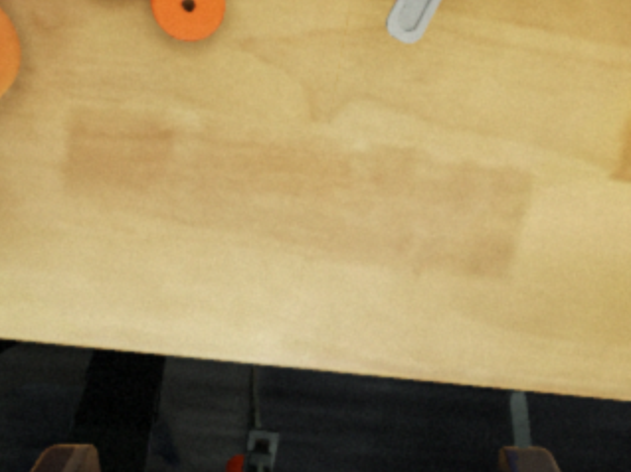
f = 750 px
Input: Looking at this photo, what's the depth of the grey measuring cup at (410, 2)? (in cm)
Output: 36.0 cm.
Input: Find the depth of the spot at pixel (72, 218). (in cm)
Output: 42.8 cm.
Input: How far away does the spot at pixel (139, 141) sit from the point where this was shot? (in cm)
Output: 41.9 cm.
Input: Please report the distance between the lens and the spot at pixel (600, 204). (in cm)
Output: 46.0 cm.
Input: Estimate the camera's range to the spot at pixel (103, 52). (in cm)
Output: 40.4 cm.
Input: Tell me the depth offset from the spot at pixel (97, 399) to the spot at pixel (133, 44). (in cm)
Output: -28.5 cm.
